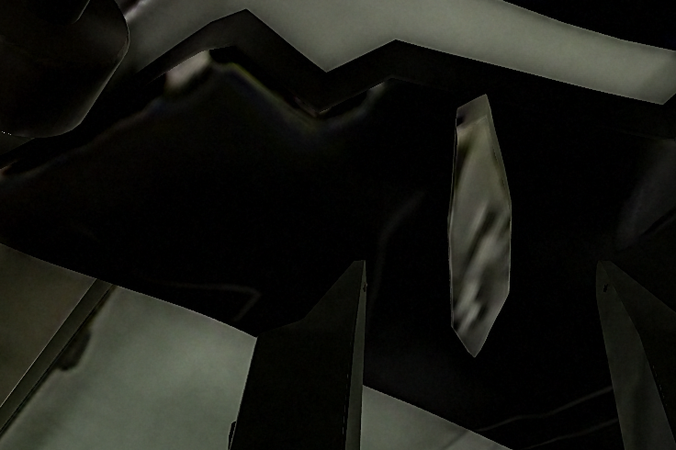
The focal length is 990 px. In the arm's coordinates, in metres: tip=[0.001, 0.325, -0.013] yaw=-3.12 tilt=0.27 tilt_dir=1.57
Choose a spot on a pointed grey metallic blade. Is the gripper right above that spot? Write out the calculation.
Pointed grey metallic blade: pixel (468, 212)
Where the gripper would land: (481, 207)
Gap right in the picture ≈ -0.002 m
Gap up in the picture ≈ -0.001 m
Picture right, in the arm's axes = (cos(yaw), sin(yaw)) = (cos(-3.12), sin(-3.12)) = (-1.000, -0.022)
Picture up, in the arm's axes = (-sin(yaw), cos(yaw)) = (0.022, -1.000)
Move = gap right × picture right + gap up × picture up = -0.002 × (-1.000, -0.022) + (-0.001) × (0.022, -1.000) = (0.002, 0.001) m
Goal = tip + move = (0.001, 0.325) + (0.002, 0.001) = (0.003, 0.326) m
Distance to move = √(0.002² + 0.001²) = 0.002 m
Lined up (within 0.02 m)? 0.002 < 0.02, so yes
